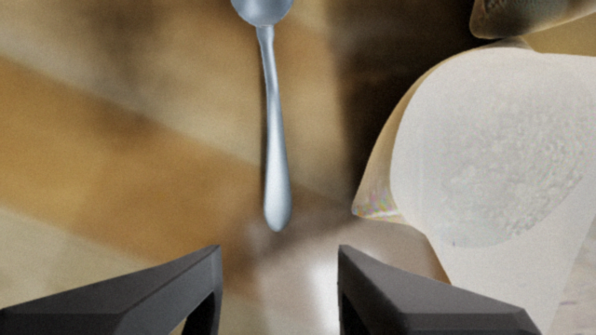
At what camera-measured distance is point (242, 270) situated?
0.866ft

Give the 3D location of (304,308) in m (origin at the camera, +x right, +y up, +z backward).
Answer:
(0.003, -0.069, -0.273)

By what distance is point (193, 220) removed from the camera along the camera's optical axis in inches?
10.03

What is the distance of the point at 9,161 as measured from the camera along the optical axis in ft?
0.786

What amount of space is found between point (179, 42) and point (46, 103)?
0.061 meters

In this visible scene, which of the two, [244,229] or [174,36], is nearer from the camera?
[174,36]

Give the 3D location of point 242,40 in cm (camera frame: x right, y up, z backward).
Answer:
(-2.3, 5.3, -23.5)

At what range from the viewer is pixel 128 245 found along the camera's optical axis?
10.05 inches

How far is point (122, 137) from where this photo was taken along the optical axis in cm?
24.1

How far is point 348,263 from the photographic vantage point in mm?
125

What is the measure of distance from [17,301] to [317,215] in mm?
143

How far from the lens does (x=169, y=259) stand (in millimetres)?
259

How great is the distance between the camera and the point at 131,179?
247 mm

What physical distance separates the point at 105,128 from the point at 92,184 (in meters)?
0.026

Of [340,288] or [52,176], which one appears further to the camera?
[52,176]

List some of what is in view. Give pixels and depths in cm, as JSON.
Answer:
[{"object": "silver metal spoon", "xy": [278, 211], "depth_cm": 25.1}]

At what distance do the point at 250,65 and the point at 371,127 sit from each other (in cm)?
6.0

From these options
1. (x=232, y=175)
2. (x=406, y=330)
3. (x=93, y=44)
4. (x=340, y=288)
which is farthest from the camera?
(x=232, y=175)
